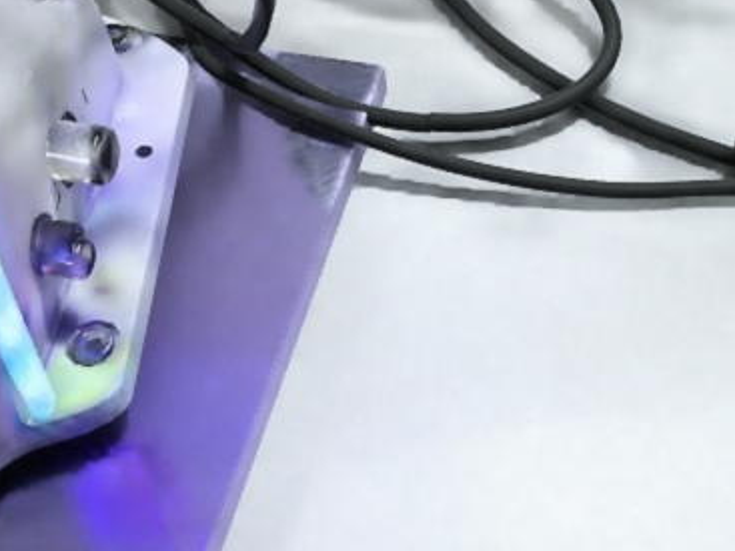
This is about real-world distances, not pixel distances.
direct distance point column 513, row 527–point column 443, row 241 - 4 in
direct distance point column 603, row 181–point column 9, row 341 - 8 in
direct distance point column 503, row 247–point column 647, row 127 - 3 in
camera range to point column 513, row 527 - 17 in
farther one between point column 9, row 341 and point column 443, row 241 - point column 443, row 241
camera depth of point column 647, row 127 - 20 in
camera-to-point column 503, row 247 distance - 19 in
point column 603, row 181 camera range - 19 in
